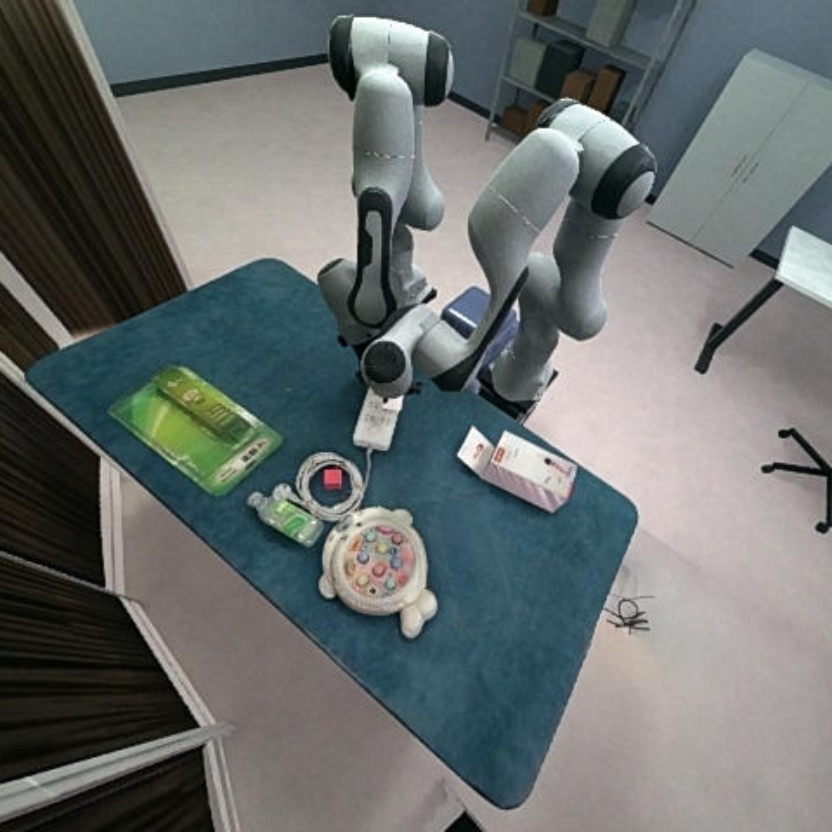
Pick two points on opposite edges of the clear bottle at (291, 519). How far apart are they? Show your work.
Actual size: about 15.2 cm
Opposite edges: (256, 499), (318, 536)
Size in pixels = sqrt((318 - 256)^2 + (536 - 499)^2) = 72 px
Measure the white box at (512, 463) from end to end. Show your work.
Actual size: about 28.7 cm
Opposite edges: (464, 440), (569, 491)
Size in pixels = sqrt((569 - 464)^2 + (491 - 440)^2) = 117 px
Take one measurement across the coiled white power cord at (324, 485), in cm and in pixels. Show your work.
Actual size: about 15.9 cm
Opposite edges: (299, 472), (360, 503)
Size in pixels = sqrt((360 - 299)^2 + (503 - 472)^2) = 68 px
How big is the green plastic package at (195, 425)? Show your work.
Actual size: about 34.5 cm
Opposite edges: (142, 383), (252, 470)
Size in pixels = sqrt((252 - 142)^2 + (470 - 383)^2) = 140 px
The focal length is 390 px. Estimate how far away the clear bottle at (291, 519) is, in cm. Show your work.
Distance = focal length * actual size / size in pixels = 390 * 15.2 / 72 = 82.3 cm
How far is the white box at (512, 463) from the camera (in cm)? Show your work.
Distance = focal length * actual size / size in pixels = 390 * 28.7 / 117 = 95.7 cm
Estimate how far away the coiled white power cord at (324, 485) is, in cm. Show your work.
Distance = focal length * actual size / size in pixels = 390 * 15.9 / 68 = 91.2 cm
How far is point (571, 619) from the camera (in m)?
0.87
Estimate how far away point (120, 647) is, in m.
0.97
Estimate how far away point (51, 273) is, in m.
1.33
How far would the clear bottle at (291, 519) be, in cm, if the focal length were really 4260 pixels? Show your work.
Distance = focal length * actual size / size in pixels = 4260 * 15.2 / 72 = 899.3 cm
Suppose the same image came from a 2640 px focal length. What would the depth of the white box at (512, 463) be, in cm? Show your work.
Distance = focal length * actual size / size in pixels = 2640 * 28.7 / 117 = 647.6 cm
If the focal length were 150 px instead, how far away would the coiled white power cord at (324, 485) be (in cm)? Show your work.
Distance = focal length * actual size / size in pixels = 150 * 15.9 / 68 = 35.1 cm
